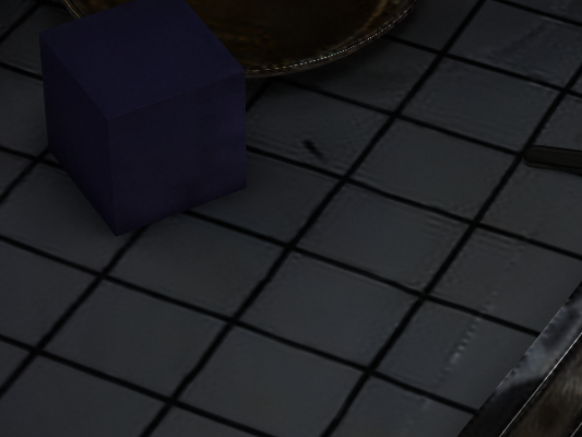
The z-distance from the camera to the point at 206,80 is 75.5 cm.
The distance between the lens and the point at 90,145 is 76.5 cm.
By my estimate, the point at 535,13 is 86.3 cm from the camera.
Going straight from the point at 206,80 to the point at 145,327 covers 8.2 cm.
By my estimate, the purple cube at pixel 145,67 is 76.0 cm from the camera.
